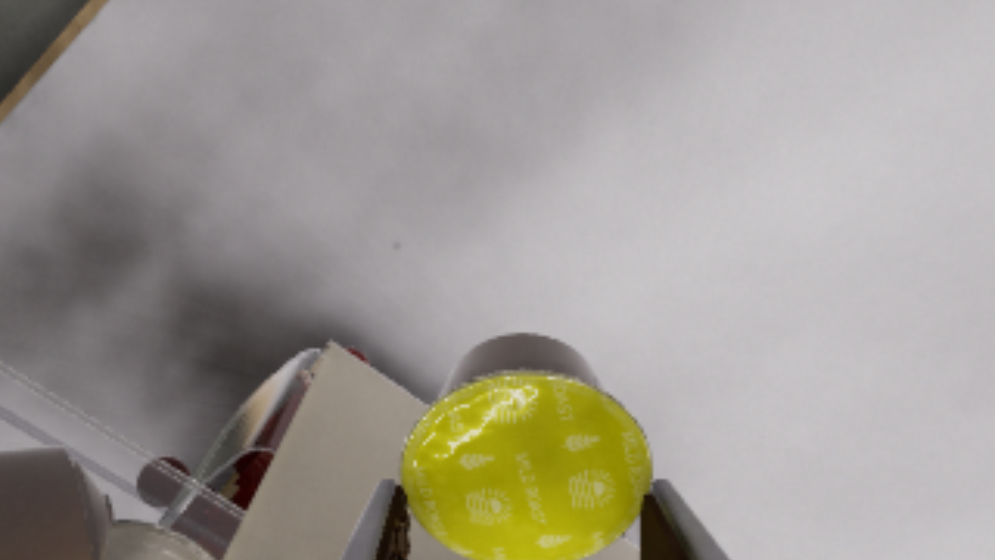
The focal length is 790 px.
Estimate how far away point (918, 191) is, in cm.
26.8
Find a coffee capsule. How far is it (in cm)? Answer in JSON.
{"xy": [561, 452], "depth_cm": 16.1}
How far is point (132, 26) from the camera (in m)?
0.269
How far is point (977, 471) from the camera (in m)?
0.307
